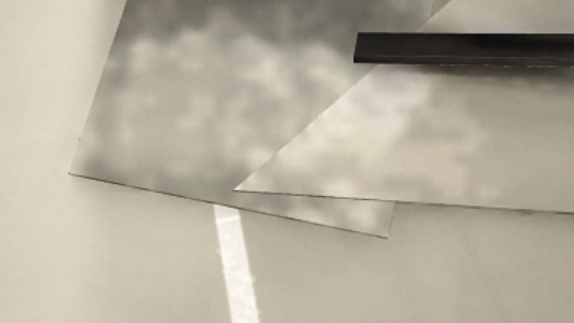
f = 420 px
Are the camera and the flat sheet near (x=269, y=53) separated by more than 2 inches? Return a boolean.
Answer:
true
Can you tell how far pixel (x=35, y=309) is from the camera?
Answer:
3.2 inches
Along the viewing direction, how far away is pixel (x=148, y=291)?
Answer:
3.3 inches
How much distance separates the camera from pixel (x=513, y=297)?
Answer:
3.4 inches
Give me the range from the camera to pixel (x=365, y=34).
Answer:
4.5 inches
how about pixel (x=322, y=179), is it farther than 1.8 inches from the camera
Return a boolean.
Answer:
true
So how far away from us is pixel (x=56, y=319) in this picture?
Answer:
3.2 inches
